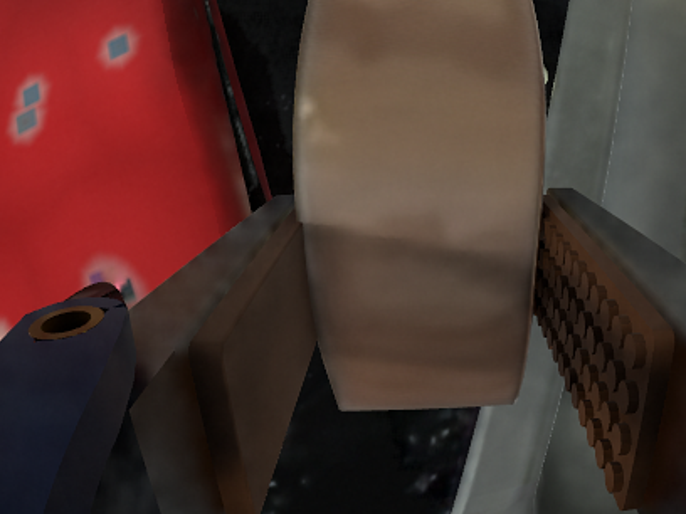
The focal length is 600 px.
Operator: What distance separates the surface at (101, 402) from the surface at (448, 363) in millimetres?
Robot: 72 mm.
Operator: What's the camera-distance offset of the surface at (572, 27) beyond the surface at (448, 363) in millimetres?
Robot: 150 mm.
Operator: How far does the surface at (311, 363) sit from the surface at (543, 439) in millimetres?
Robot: 98 mm.
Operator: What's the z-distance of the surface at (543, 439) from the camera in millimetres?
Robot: 219 mm.
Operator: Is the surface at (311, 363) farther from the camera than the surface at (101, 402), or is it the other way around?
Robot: The surface at (311, 363).
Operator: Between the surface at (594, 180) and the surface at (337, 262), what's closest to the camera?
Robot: The surface at (337, 262).
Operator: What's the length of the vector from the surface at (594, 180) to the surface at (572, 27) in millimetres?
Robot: 76 mm.
